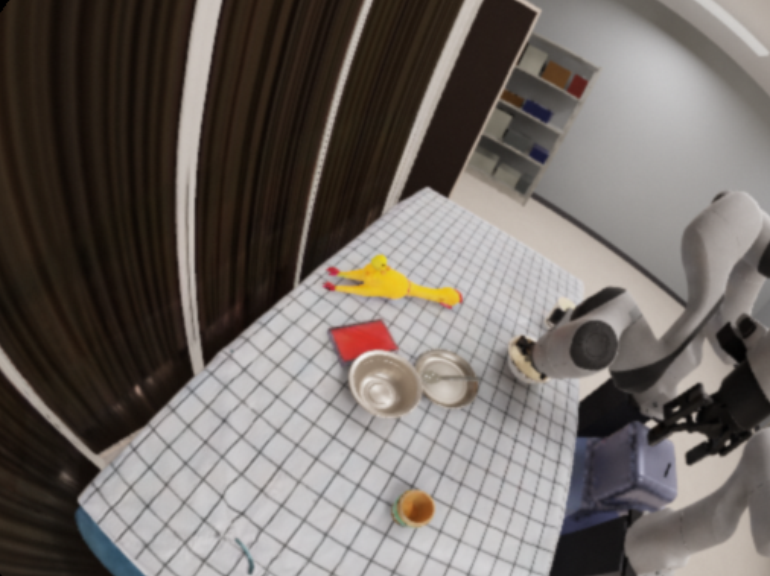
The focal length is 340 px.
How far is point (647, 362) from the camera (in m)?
0.417
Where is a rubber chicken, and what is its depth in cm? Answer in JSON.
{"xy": [385, 283], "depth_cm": 72.4}
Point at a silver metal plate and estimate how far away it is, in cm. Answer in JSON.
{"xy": [452, 392], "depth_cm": 64.9}
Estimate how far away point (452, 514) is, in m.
0.471
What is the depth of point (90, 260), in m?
0.412
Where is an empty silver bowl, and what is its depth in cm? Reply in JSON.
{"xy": [390, 389], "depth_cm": 60.7}
